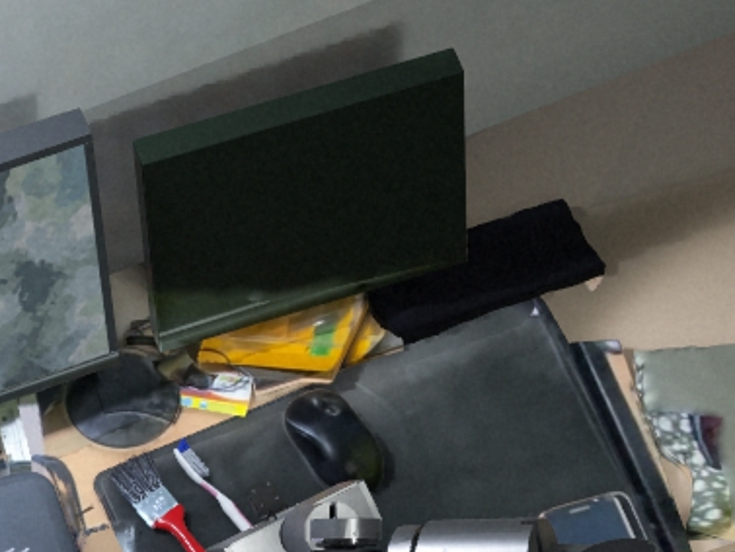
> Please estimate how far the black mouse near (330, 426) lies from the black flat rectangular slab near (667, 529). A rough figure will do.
approx. 0.3 m
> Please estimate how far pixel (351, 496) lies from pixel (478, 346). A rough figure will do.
approx. 0.3 m
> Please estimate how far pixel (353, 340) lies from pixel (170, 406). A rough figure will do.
approx. 0.2 m
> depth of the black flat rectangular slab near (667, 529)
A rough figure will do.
approx. 4.5 m
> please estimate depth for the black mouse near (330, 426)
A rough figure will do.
approx. 4.5 m
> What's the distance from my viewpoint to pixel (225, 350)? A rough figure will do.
approx. 4.5 m
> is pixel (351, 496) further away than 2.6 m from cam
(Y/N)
Y
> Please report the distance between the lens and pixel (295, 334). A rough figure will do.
approx. 4.6 m
